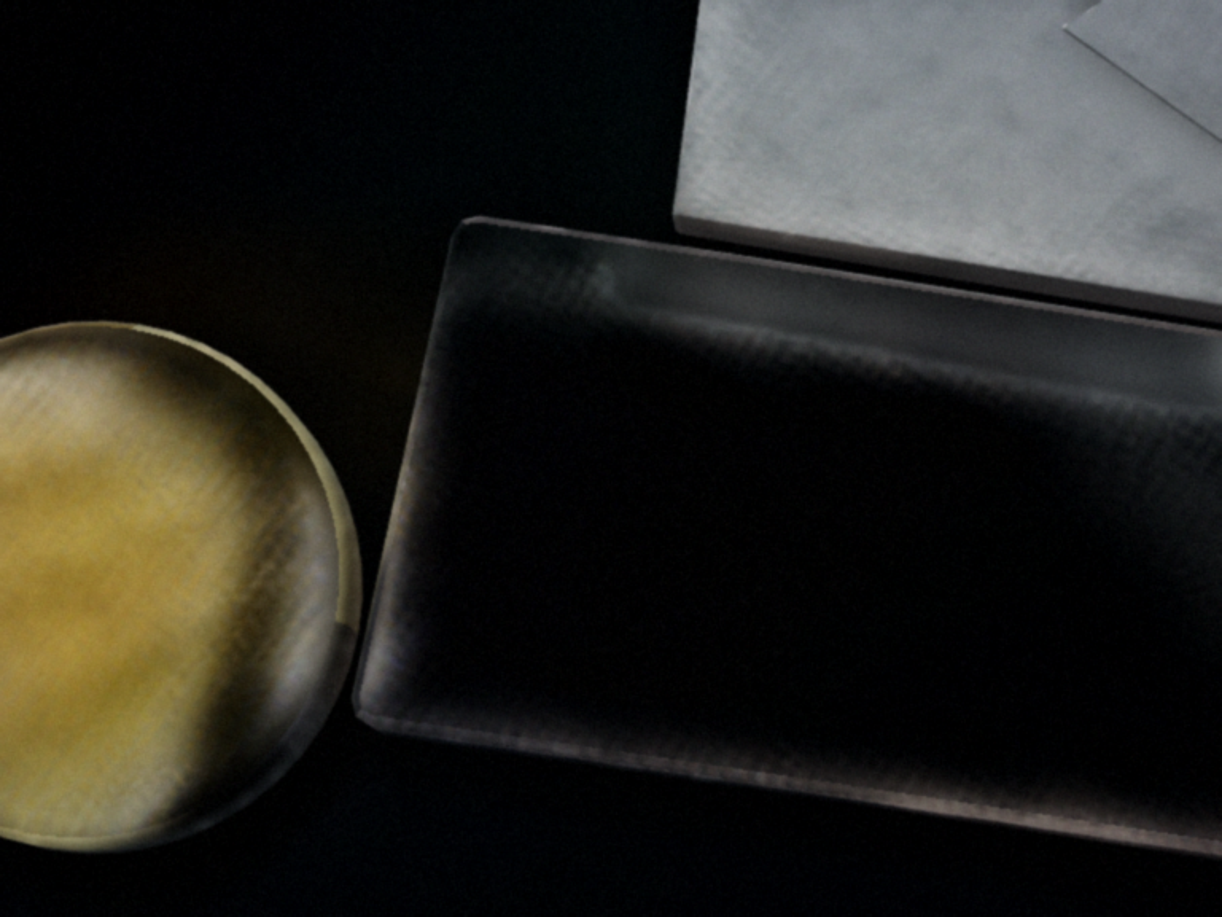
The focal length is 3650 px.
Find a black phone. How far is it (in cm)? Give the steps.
Pixel: (839, 639)
Endpoints: (784, 794), (861, 274)
Span in the image = √((861 - 784)² + (794 - 274)²) = 526 px
True span ≈ 8.0 cm
Depth = focal length × true span / span in the image = 3650 × 8.0 / 526 = 55.5 cm
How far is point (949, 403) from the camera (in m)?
0.55
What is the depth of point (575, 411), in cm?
55.4
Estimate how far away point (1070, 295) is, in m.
0.57
